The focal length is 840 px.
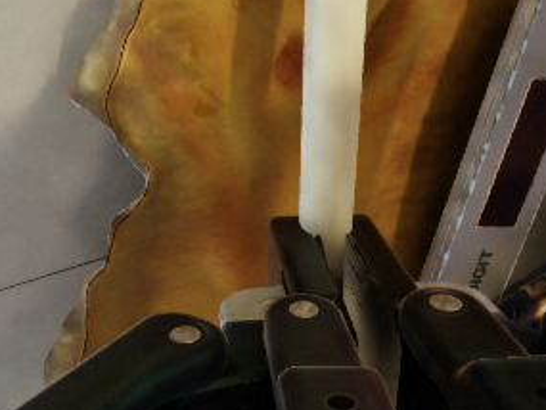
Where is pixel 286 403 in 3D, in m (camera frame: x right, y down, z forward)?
(0.001, 0.023, 0.098)

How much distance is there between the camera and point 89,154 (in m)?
0.228

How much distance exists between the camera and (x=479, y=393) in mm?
103

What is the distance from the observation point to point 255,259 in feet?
0.719

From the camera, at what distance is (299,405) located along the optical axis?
96 millimetres

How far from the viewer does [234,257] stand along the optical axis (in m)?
0.215

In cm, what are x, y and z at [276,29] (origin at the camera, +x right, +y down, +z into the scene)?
(0.1, -3.7, 18.1)

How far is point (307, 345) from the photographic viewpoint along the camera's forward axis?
0.116 metres

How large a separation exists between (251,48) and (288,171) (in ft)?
0.119

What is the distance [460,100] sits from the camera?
22.2cm

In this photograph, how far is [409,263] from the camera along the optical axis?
232 millimetres

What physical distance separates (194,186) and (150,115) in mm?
21

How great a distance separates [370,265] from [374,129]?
0.242 ft

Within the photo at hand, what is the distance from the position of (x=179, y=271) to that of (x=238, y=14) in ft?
0.212

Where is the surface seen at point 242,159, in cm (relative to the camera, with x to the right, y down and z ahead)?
(-0.7, -1.0, 19.5)

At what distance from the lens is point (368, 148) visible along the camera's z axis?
21.6cm

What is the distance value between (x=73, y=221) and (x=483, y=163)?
0.361 ft
